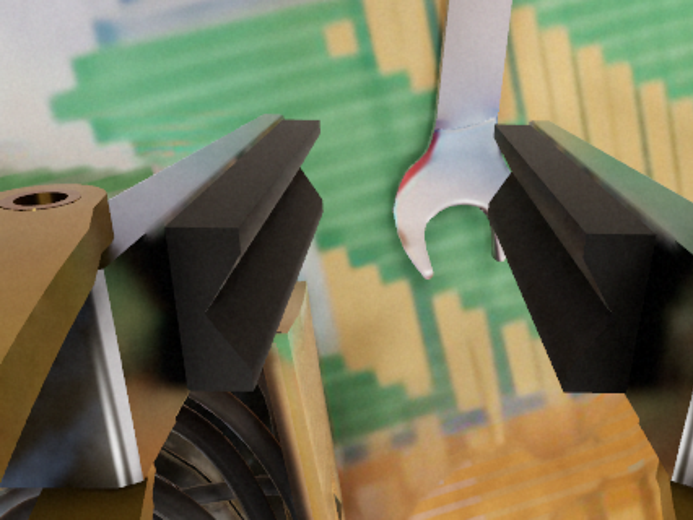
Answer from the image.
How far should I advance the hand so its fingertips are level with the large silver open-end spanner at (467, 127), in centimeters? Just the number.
8
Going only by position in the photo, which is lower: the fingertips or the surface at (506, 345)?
the surface at (506, 345)
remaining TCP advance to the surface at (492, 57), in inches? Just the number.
3
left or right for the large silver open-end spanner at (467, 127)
right
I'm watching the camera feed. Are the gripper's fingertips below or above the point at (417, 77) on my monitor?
below
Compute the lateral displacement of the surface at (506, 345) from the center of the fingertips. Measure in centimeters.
right 4
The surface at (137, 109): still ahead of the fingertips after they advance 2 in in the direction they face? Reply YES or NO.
YES
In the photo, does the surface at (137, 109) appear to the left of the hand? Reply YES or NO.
YES
